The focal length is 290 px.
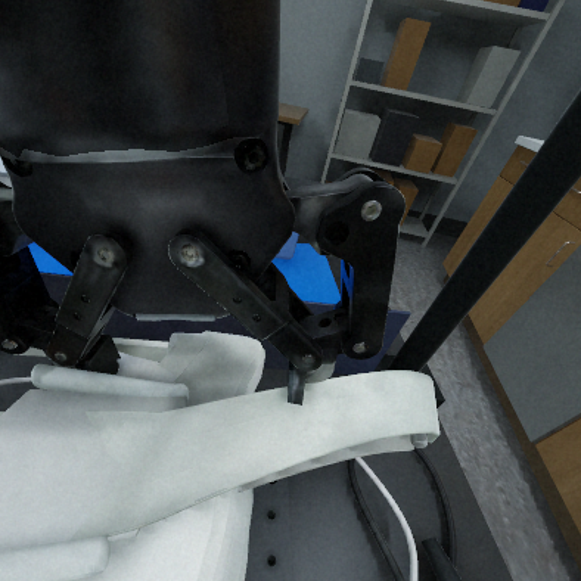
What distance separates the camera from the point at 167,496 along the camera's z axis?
82 millimetres

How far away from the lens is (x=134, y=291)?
9.6 cm

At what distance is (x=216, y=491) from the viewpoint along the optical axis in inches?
3.43

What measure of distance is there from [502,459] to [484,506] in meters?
0.258

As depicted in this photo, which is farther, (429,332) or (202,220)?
(429,332)

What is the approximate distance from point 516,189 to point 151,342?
257mm

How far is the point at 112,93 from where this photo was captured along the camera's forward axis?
0.170 ft

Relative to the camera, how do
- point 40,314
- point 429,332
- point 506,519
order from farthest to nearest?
1. point 506,519
2. point 429,332
3. point 40,314

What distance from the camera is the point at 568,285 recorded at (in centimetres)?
124.0

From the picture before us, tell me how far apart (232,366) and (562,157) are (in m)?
0.222

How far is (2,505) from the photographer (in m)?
0.062

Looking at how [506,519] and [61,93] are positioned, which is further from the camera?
[506,519]

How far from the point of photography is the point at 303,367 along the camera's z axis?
11.2cm

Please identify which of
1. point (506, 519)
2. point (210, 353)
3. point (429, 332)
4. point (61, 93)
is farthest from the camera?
point (506, 519)

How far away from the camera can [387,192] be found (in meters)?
0.084

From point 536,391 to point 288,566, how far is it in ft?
4.582

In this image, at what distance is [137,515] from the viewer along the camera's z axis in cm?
7.5

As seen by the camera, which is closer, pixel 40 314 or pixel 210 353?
pixel 40 314

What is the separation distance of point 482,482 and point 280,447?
4.385ft

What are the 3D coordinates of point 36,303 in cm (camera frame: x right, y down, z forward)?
(-11.3, 0.8, 11.7)

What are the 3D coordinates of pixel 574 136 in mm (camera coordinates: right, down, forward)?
(151, -75, 201)

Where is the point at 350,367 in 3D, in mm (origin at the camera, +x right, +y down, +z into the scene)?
(58, 90, 301)

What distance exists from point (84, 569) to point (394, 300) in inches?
81.29
